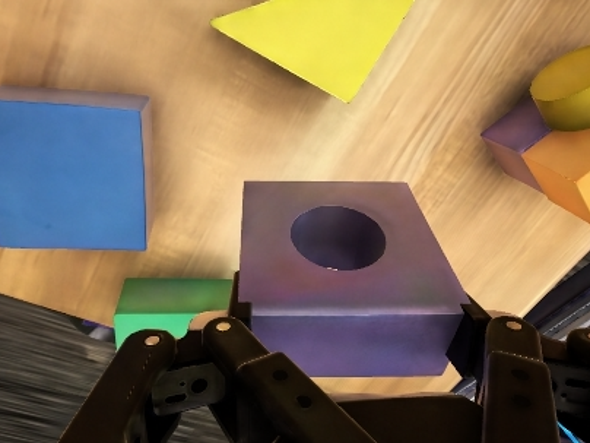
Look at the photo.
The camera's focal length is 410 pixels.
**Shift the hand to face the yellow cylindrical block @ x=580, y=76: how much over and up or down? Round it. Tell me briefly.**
12 cm right and 8 cm up, then it's aligned.

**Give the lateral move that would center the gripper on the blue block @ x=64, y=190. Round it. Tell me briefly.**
From here, 12 cm left.

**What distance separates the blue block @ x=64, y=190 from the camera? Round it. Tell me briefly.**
That's 20 cm.

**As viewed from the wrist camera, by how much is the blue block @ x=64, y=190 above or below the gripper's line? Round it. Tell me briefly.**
The blue block @ x=64, y=190 is 3 cm up.

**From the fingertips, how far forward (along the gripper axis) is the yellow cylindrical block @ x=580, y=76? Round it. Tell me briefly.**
Close to 6 cm.

